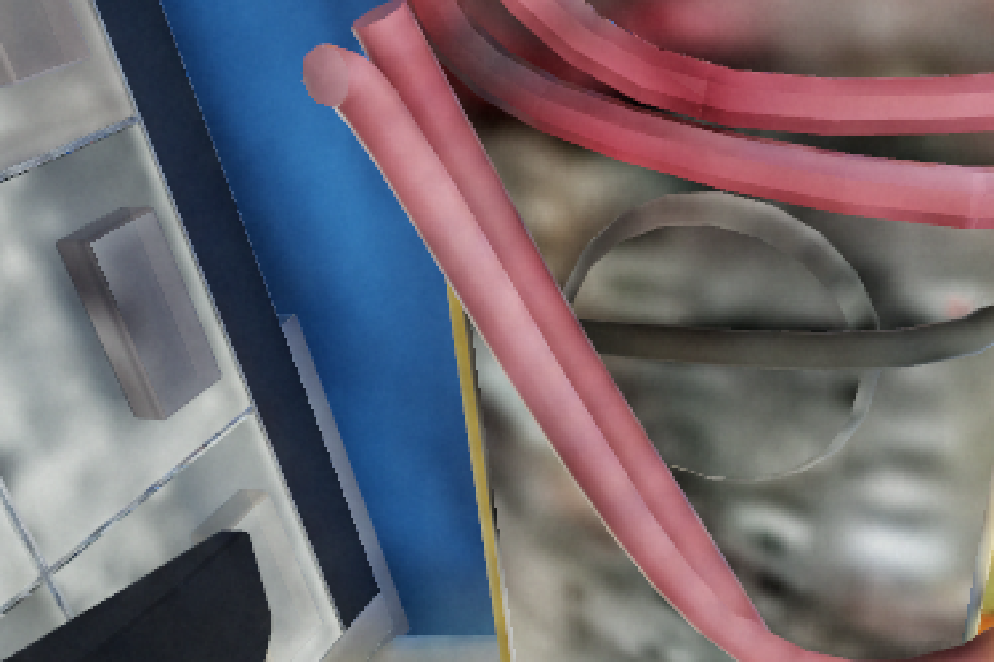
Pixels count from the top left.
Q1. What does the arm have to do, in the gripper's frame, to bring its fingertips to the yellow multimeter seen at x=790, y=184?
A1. 0.5 inches to the right / 1.5 inches up / 0.6 inches forward

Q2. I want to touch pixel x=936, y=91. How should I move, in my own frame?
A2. 1.1 inches to the right / 1.8 inches up / 0.8 inches forward

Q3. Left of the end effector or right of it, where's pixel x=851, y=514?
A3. right

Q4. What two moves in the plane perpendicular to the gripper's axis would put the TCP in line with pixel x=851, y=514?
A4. 1.0 inches to the right / 0.7 inches down

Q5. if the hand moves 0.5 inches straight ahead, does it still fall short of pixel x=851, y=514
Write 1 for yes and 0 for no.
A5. 1

